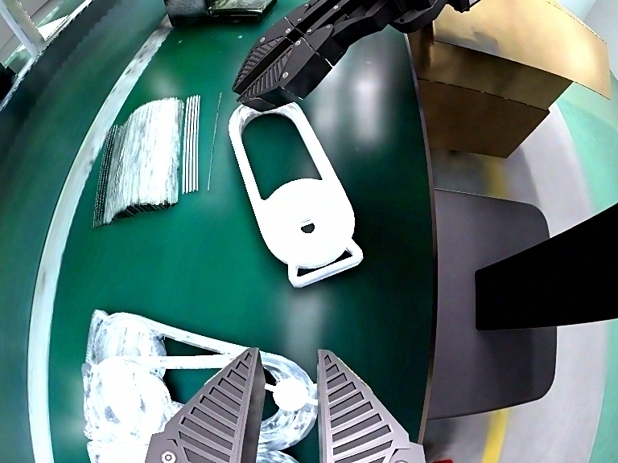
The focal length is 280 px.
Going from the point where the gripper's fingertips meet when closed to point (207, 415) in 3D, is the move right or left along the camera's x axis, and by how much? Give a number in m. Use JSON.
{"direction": "left", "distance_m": 0.024}

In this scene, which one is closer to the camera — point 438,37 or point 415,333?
point 415,333

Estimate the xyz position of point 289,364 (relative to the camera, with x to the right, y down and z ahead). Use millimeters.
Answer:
(-11, 76, 147)

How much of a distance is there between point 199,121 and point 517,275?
1.867ft

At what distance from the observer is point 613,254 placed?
0.208 m

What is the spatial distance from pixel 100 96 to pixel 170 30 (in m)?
0.145

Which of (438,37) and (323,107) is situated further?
(438,37)

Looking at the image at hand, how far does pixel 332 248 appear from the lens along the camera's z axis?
196mm

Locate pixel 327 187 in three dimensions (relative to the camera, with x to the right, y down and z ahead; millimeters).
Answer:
(13, -32, 201)

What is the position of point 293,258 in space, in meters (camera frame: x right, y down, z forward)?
(-0.011, 0.019, 0.194)

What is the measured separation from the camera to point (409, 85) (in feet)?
0.839

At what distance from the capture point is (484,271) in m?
0.551

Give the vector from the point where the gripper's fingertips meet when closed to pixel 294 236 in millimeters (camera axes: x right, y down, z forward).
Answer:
(-3, -52, 98)

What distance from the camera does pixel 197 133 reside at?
23.4 centimetres

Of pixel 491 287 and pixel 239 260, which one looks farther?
pixel 491 287

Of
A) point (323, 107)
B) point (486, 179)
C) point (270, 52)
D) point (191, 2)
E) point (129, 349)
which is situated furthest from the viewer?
point (486, 179)

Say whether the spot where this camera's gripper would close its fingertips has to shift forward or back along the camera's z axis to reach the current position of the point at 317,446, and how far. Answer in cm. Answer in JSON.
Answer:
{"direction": "forward", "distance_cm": 5.3}

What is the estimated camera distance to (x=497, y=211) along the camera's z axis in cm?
64.7

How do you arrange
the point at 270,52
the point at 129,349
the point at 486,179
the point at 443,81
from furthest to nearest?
the point at 486,179 → the point at 443,81 → the point at 270,52 → the point at 129,349

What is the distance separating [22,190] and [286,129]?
0.359 meters

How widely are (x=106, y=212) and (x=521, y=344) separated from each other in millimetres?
852

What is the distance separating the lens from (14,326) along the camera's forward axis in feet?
0.569

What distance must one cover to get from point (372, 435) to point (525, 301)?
1.649 ft

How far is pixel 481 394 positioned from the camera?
49.9cm

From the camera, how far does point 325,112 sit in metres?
0.241

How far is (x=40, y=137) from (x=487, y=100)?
1.176 meters

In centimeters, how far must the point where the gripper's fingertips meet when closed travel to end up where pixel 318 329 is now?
8.2
